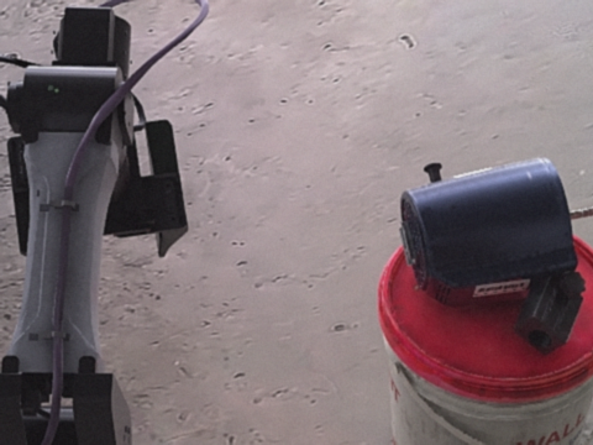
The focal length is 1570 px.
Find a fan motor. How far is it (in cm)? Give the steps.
Location: (561, 292)
Edge pixels: (534, 348), (566, 272)
Size in pixels = √((566 − 534)² + (348 − 272)²) = 82 px
Actual size ≈ 7.4 cm
Distance = focal length × actual size ÷ size in pixels = 1570 × 7.4 ÷ 82 = 141.7 cm
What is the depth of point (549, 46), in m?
2.153
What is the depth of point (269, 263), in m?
1.829
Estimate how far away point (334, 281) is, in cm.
181.2
